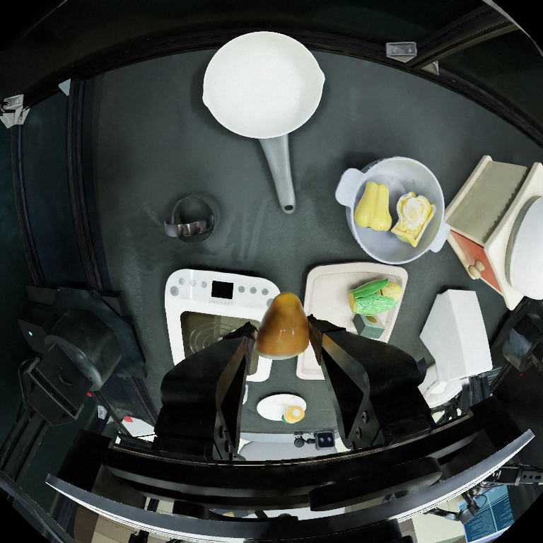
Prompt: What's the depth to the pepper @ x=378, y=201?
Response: approx. 9.8 in

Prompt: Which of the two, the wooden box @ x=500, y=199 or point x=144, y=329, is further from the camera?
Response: point x=144, y=329

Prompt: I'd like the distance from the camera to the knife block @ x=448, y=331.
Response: approx. 11.3 in

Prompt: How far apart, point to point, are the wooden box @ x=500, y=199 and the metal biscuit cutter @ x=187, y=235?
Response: approx. 14.3 in

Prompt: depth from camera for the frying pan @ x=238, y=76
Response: approx. 7.8 in

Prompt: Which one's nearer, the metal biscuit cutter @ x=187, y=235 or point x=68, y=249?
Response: the metal biscuit cutter @ x=187, y=235

